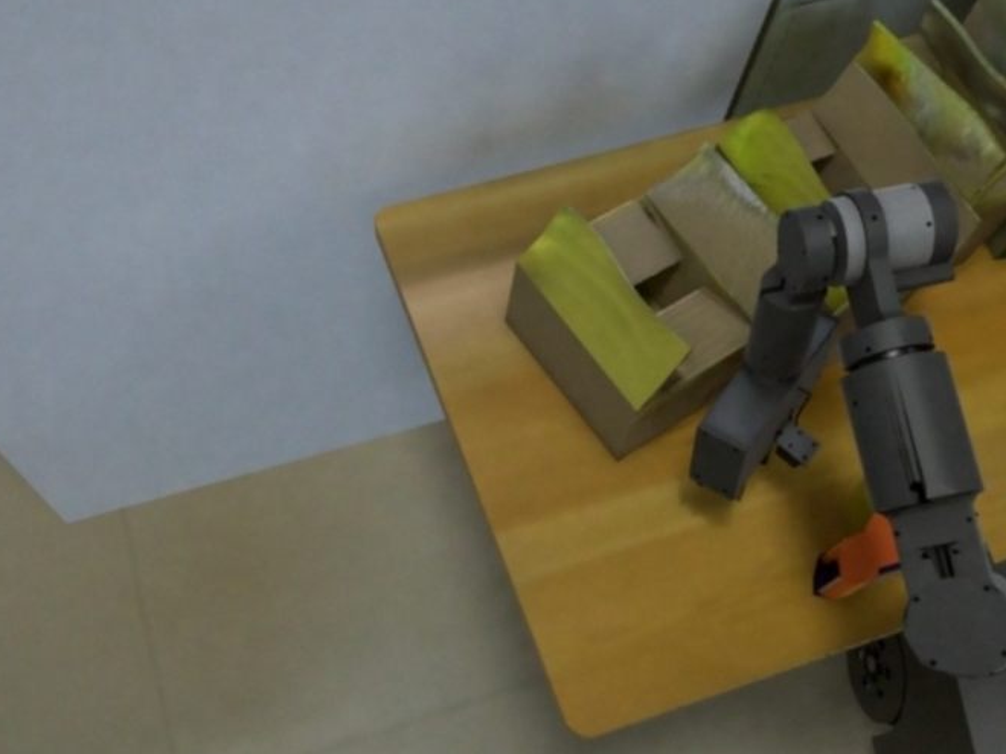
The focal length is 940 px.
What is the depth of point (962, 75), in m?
0.925
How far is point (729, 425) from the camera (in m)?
0.745
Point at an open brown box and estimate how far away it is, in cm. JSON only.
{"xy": [672, 320], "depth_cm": 87.5}
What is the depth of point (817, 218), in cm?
61.9
